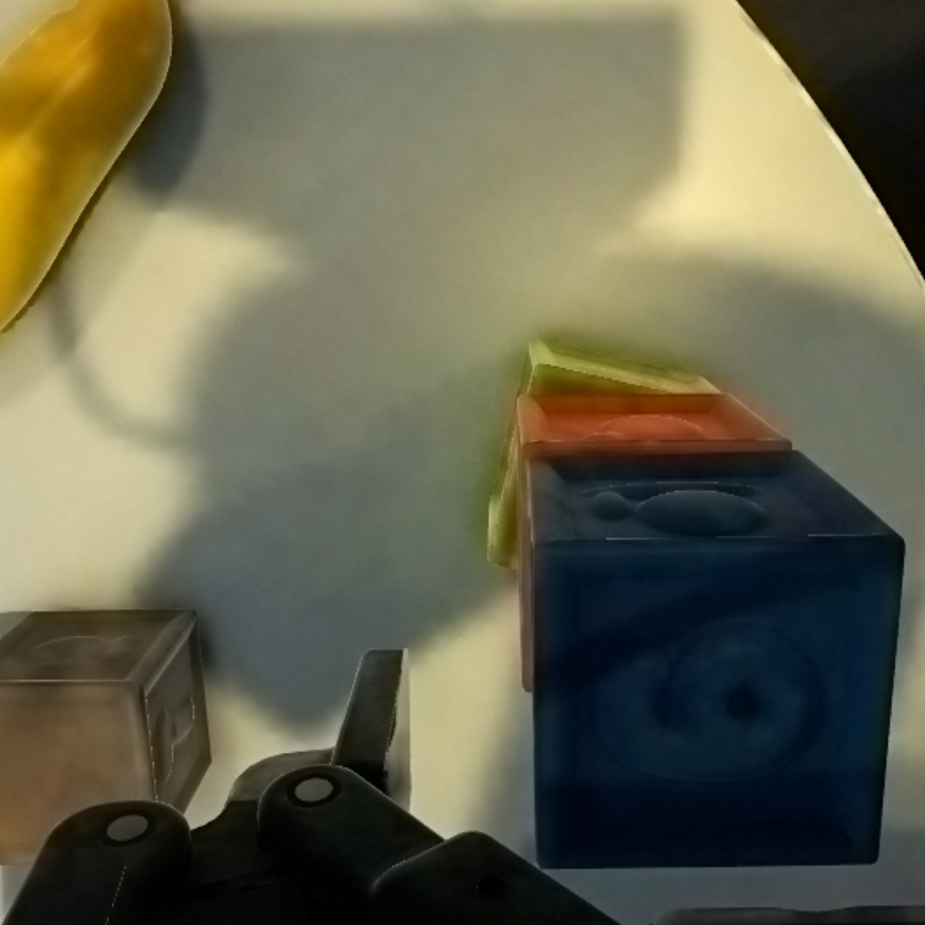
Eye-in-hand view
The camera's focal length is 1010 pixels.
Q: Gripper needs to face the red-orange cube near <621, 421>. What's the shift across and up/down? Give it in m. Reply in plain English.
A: You point straight at the red-orange cube near <621, 421> after moving 0.001 m left and 0.028 m up.
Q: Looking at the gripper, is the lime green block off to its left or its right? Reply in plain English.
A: Compared with the jaws, the lime green block is off to the left.
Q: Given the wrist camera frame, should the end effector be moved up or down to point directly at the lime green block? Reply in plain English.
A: For the jaws to point directly at the lime green block, the camera frame direction is up.
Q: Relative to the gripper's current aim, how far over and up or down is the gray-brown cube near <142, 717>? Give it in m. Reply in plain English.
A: The alignment correction needed for the gray-brown cube near <142, 717> in the gripper's own frame is 0.123 m left and 0.058 m down.
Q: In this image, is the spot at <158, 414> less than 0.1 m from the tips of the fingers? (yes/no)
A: no
